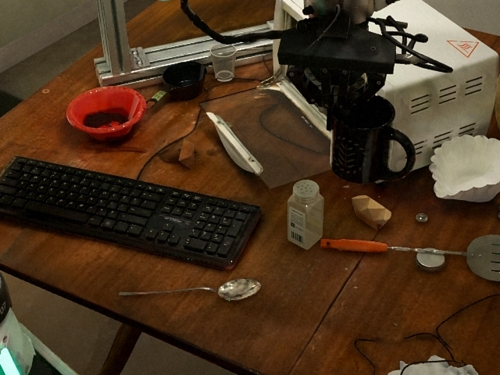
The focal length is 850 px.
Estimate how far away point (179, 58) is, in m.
1.698
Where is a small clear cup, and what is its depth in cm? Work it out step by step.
Position in the image: (223, 66)
Opposite edges: (212, 62), (235, 62)
Apparent span = 235 − 212 = 23 px
Actual span ≈ 4.5 cm
Distance = focal length × actual span ÷ apparent span = 850 × 4.5 ÷ 23 = 166.3 cm
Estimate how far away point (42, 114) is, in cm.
163.7
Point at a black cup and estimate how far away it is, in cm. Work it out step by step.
Position in the image: (376, 134)
Opposite edges: (331, 143), (405, 135)
Apparent span = √((405 − 331)² + (143 − 135)²) = 74 px
Actual span ≈ 10.3 cm
Distance = focal length × actual span ÷ apparent span = 850 × 10.3 ÷ 74 = 118.3 cm
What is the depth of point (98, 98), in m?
1.607
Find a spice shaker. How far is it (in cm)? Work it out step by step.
Position in the image: (312, 230)
Opposite edges: (287, 220), (322, 220)
Apparent span = 322 − 287 = 35 px
Actual span ≈ 5.5 cm
Distance = focal length × actual span ÷ apparent span = 850 × 5.5 ÷ 35 = 133.6 cm
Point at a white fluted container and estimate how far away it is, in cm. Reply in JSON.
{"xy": [462, 176], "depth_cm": 145.1}
